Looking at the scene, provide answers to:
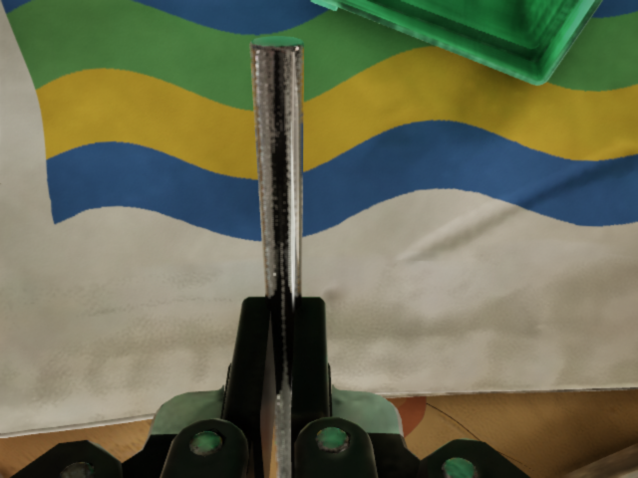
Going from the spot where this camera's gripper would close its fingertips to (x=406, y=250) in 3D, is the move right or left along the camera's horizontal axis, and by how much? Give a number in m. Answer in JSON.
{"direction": "right", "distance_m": 0.038}

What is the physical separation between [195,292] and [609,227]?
0.491 feet

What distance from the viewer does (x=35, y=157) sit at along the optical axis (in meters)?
0.222

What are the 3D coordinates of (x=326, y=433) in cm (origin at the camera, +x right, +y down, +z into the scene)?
(0.1, 3.0, 10.0)

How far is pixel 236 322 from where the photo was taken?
0.241m

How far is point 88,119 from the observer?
217 mm

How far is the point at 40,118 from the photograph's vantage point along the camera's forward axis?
216mm

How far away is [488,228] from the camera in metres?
0.231

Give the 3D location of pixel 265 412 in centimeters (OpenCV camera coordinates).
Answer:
(-1.0, 3.1, 11.7)

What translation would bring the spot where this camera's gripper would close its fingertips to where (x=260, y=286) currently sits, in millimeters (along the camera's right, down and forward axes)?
(-14, -3, 95)

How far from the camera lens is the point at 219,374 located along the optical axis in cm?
24.3

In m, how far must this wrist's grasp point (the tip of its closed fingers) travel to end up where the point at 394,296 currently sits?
0.100

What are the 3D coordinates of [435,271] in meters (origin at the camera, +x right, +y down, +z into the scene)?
(0.041, 0.012, 0.235)

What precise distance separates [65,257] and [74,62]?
0.067m

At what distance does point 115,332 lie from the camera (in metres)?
0.235

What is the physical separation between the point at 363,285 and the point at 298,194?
0.394 ft

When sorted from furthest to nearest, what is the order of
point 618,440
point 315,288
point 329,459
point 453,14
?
point 618,440 > point 315,288 > point 453,14 > point 329,459

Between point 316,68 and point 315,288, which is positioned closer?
point 316,68

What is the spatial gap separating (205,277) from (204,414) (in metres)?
0.128

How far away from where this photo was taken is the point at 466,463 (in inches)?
3.74

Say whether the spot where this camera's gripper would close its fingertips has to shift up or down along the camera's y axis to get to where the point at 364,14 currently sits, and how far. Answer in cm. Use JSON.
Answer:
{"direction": "up", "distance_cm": 8.3}

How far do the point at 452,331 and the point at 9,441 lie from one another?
0.182 metres

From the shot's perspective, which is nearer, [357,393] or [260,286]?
[357,393]

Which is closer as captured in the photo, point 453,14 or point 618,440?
point 453,14

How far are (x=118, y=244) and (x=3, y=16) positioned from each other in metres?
0.081

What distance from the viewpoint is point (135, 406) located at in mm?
239

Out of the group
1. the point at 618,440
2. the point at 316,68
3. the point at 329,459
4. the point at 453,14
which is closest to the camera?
the point at 329,459
